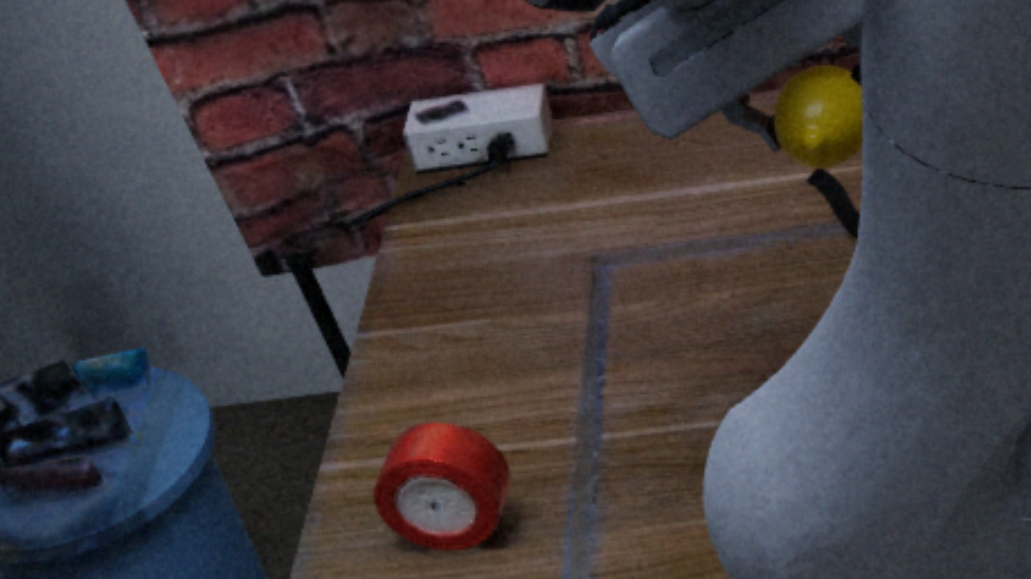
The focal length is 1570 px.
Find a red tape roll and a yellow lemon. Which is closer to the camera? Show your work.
Red tape roll: pixel (444, 492), depth ≈ 112.2 cm
Yellow lemon: pixel (834, 104), depth ≈ 96.8 cm
Comparison: 96.8 < 112.2
Closer to the camera: yellow lemon
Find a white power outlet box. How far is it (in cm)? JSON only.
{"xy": [500, 125], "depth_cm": 155.0}
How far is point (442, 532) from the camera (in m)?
1.150
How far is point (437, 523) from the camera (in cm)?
114.4
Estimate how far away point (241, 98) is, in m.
1.582
